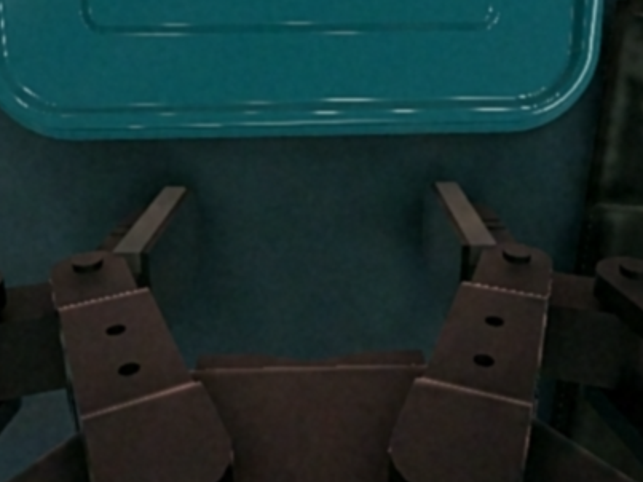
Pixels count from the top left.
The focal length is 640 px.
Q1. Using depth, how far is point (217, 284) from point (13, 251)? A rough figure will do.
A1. 5 centimetres

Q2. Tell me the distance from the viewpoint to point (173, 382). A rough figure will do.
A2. 8 centimetres

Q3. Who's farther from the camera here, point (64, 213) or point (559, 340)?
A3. point (64, 213)

